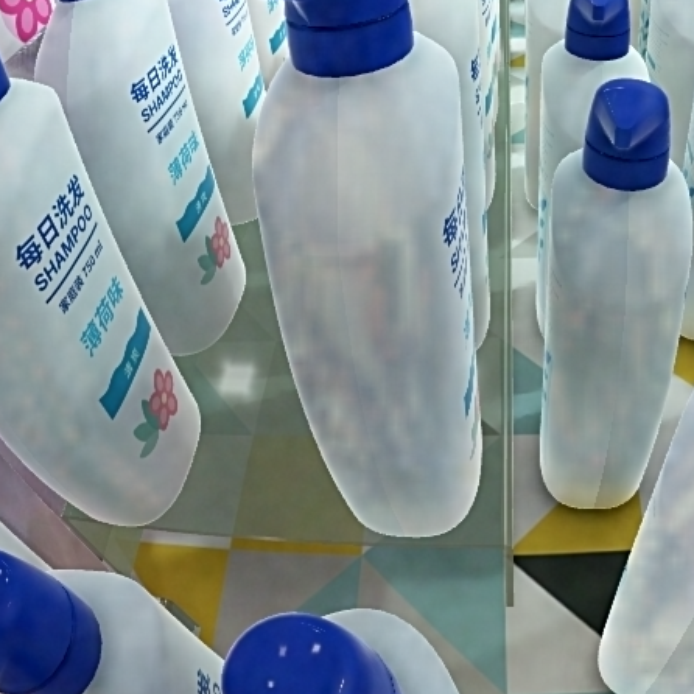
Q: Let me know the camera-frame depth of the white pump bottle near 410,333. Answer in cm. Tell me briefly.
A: About 20.7 cm.
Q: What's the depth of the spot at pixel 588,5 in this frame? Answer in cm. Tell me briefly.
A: It's about 30.7 cm away.
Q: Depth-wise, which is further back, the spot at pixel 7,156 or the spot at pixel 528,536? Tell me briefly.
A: Farther: the spot at pixel 528,536
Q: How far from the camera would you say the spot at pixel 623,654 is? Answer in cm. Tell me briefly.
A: That's 24.9 cm.
